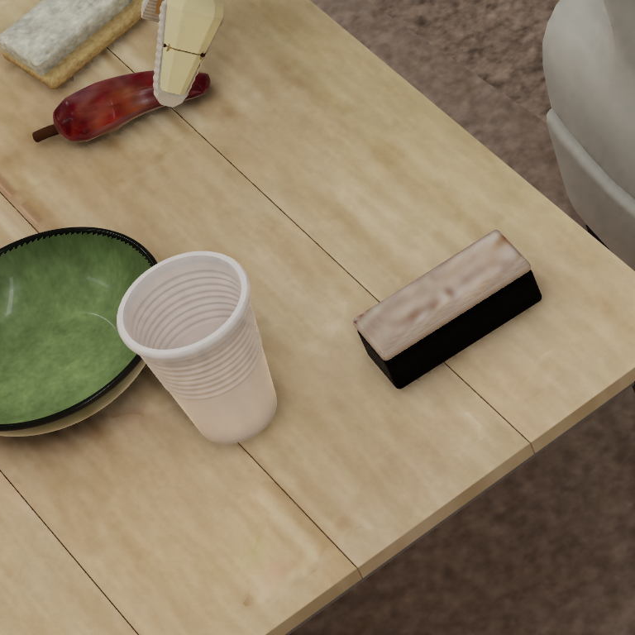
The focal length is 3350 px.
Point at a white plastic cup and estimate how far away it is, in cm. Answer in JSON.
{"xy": [214, 335], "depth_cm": 238.5}
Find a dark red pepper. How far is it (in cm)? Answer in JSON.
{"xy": [89, 116], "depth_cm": 275.4}
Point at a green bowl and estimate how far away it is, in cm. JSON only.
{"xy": [35, 348], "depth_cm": 261.6}
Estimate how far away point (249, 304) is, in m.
2.410
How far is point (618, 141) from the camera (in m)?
2.889
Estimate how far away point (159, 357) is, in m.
2.392
